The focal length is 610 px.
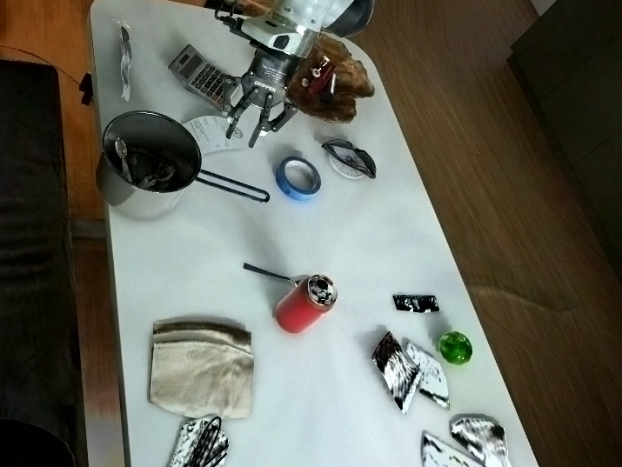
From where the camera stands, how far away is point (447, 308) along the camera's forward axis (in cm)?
129.9

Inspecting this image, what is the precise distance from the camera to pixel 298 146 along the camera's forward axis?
1333 millimetres

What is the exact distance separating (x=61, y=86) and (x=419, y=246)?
1.37 metres

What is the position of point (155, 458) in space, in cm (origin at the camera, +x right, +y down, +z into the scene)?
(-22.2, 32.1, 87.0)

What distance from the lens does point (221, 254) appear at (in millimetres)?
1095

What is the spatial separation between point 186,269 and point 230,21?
43.6cm

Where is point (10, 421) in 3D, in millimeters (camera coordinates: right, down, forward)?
(-422, 264, 838)

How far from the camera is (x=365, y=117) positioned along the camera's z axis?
149.7cm

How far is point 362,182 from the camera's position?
1372 millimetres

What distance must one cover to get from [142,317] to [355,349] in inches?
15.62

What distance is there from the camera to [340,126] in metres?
1.44

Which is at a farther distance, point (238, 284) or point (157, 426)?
point (238, 284)

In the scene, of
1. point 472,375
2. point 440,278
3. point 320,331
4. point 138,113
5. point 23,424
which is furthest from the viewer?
point 440,278

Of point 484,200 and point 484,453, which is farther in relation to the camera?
point 484,200

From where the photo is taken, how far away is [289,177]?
127.2cm

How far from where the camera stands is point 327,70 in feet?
4.66

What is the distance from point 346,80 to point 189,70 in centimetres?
41.6

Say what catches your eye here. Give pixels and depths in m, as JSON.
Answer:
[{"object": "flat beige square", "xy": [215, 360], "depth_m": 0.974}, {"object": "flat irregular packet", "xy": [488, 442], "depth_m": 1.156}, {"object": "red can", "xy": [290, 316], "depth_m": 1.038}, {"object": "steel pot", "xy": [146, 146], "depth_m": 1.112}, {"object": "blue tape", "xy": [296, 196], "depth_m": 1.236}, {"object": "speckled packet", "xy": [201, 443], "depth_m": 0.907}]
